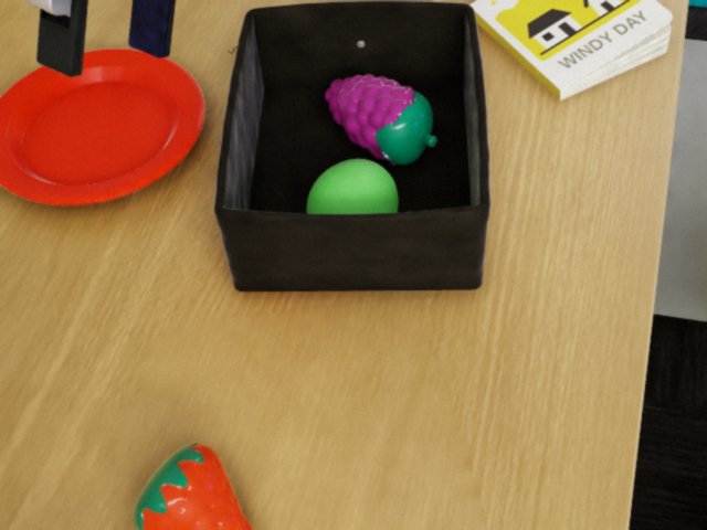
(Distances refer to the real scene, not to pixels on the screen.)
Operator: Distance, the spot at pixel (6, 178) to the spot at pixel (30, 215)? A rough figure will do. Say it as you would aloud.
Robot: one inch
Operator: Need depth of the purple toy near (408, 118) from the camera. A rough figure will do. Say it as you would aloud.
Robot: twenty-one inches
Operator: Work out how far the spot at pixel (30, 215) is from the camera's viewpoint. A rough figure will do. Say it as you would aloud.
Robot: twenty-two inches
